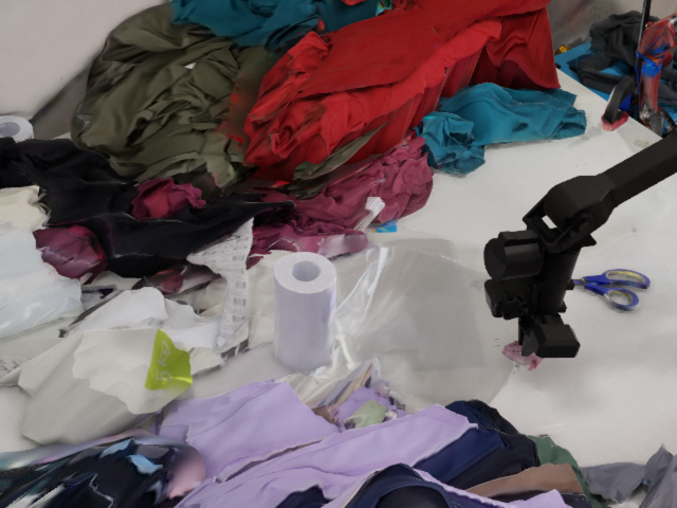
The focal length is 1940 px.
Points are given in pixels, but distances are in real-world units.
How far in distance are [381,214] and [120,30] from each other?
558mm

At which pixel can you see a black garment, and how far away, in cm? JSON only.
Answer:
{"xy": [72, 199], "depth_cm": 301.9}

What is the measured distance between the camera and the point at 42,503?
256.7 centimetres

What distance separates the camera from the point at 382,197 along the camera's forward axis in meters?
3.155

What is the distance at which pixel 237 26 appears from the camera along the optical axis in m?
3.283

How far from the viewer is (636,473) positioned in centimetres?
271.5

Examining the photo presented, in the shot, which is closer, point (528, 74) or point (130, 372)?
point (130, 372)

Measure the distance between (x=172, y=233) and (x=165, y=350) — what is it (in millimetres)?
255

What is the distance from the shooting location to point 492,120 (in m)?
3.298

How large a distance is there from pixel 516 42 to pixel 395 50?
0.860 feet

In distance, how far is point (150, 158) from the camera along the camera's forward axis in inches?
124.07

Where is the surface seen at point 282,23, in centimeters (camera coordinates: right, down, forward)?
(-9.3, -38.5, 325.6)

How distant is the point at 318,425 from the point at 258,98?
68.6cm

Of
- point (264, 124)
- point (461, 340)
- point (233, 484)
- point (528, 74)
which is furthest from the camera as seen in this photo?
point (528, 74)

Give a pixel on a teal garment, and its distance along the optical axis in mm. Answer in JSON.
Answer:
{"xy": [478, 116], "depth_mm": 3302}

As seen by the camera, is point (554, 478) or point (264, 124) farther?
point (264, 124)

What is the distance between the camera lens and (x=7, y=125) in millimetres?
3215

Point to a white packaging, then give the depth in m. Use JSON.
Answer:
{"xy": [73, 394], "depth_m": 2.708}

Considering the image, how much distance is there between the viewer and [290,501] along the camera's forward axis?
2.518 metres

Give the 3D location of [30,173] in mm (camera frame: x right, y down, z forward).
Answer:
(-483, -127, 3046)

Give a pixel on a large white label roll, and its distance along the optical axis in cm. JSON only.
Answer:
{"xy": [304, 278], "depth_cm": 283.6}
